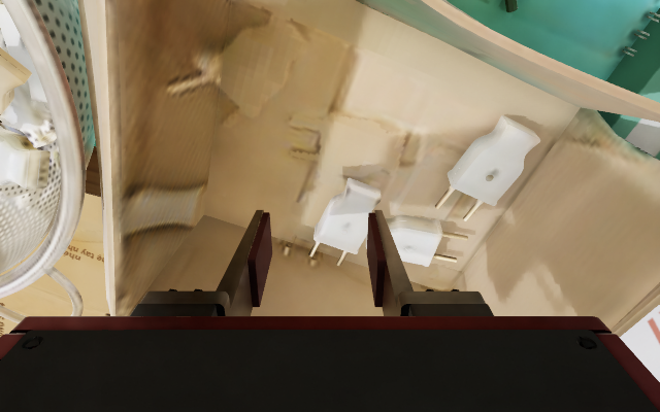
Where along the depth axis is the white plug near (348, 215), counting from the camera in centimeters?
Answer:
23.5 cm
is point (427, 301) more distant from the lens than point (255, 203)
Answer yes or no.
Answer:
No
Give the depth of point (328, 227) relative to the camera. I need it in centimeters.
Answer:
23.9 cm
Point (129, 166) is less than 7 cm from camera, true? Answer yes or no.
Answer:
No
